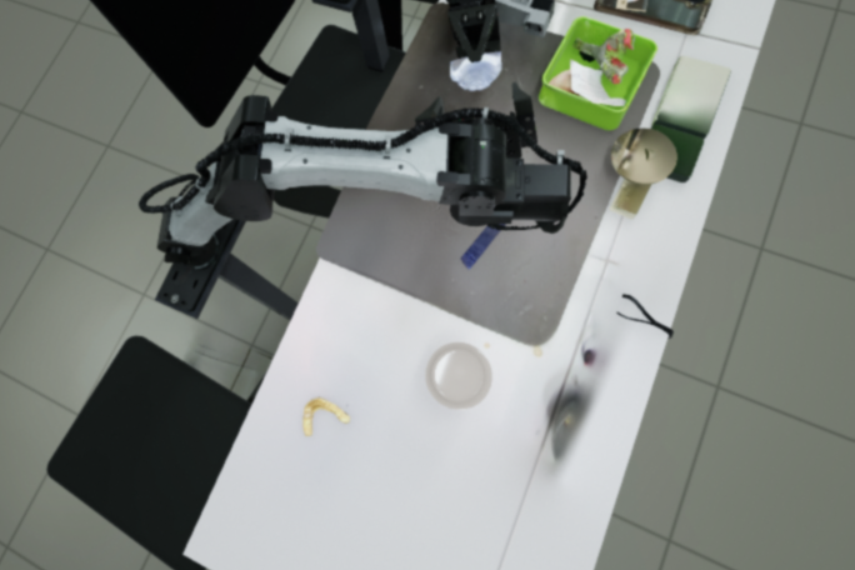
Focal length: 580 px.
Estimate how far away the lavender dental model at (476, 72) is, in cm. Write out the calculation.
Actual size ≈ 7.0 cm
Endpoints: (451, 77), (501, 68)
Apparent size = sqrt((501 - 451)^2 + (77 - 68)^2) = 51 px
Distance = focal length * actual size / apparent size = 580 * 7.0 / 51 = 79.6 cm
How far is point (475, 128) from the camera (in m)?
0.57
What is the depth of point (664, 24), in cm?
96.3
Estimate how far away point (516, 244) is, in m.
0.91
